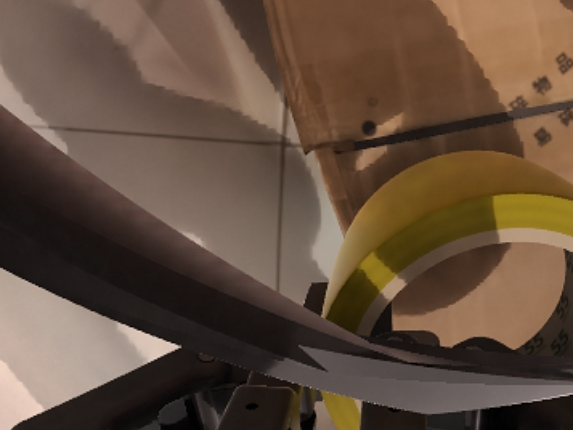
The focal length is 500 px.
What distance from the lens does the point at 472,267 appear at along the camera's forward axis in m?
0.193

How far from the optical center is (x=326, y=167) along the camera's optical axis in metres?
0.192

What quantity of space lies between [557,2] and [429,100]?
0.067 metres

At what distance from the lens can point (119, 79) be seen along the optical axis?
47.3 cm

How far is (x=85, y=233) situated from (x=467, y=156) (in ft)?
0.454

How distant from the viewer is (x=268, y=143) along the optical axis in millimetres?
471

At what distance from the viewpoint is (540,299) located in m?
0.198

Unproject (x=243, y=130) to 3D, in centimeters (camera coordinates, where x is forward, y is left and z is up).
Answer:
(47.1, 4.2, 8.0)

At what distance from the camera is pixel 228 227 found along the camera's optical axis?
500 millimetres

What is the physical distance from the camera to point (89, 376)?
583 mm

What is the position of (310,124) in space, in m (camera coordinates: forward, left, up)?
(0.185, -0.009, 0.034)

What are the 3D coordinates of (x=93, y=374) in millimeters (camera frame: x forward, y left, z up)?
(581, 248, -203)

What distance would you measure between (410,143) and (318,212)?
30.4cm

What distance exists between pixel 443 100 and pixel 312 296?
3.49 inches

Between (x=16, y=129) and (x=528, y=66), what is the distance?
0.629ft

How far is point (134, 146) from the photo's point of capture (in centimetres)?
49.0

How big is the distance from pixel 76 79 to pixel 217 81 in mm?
158

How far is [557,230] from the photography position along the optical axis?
0.102 m
